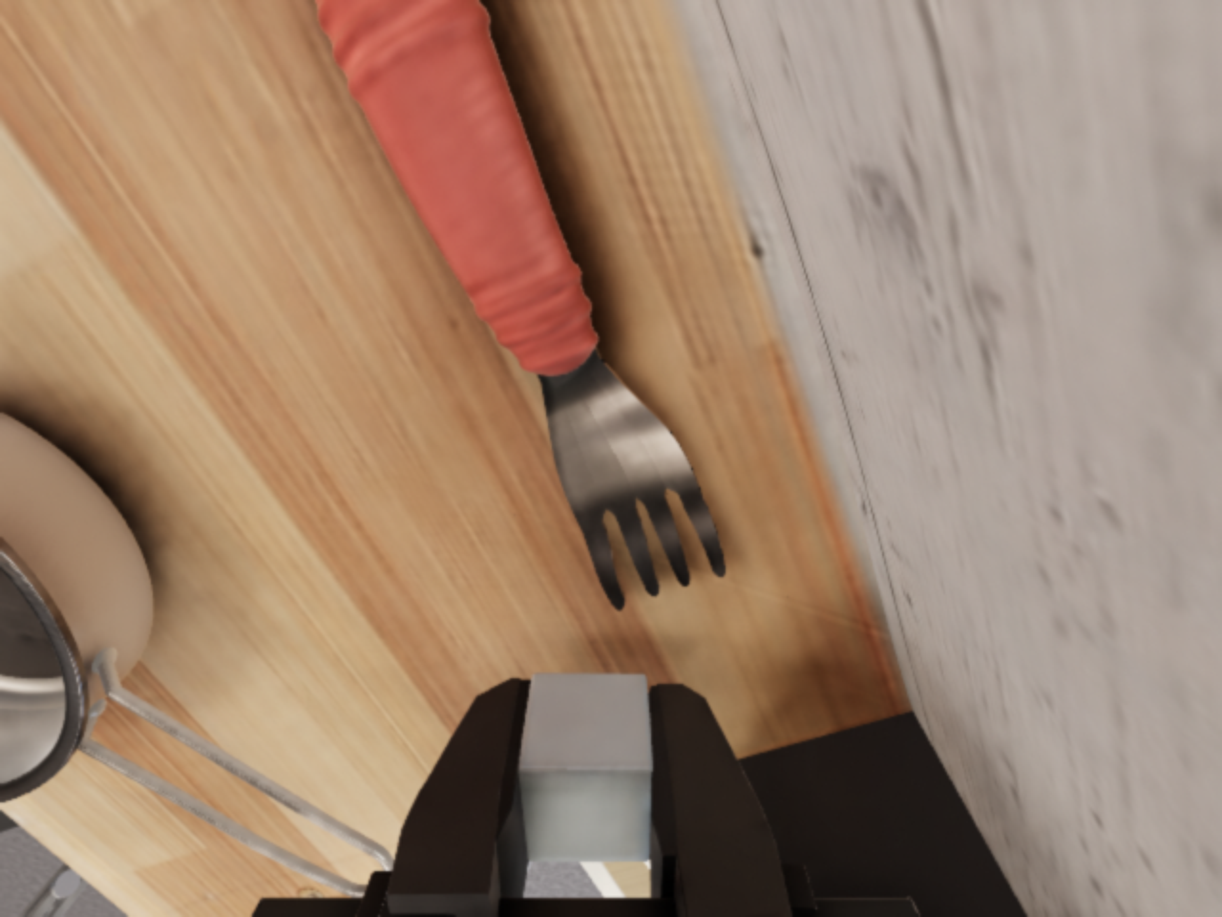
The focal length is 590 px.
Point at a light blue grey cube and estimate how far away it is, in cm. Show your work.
Pixel: (568, 713)
Opposite edges: (519, 767), (653, 767)
Size in pixels = 653 − 519 = 134 px
Actual size ≈ 2.3 cm
Distance = focal length × actual size ÷ size in pixels = 590 × 2.3 ÷ 134 = 10.1 cm
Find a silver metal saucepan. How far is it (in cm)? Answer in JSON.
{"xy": [67, 587], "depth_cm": 11.1}
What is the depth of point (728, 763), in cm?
10.1
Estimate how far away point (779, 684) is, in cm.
14.1
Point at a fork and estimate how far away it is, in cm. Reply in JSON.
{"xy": [422, 127], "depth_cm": 8.3}
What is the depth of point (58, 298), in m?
0.111
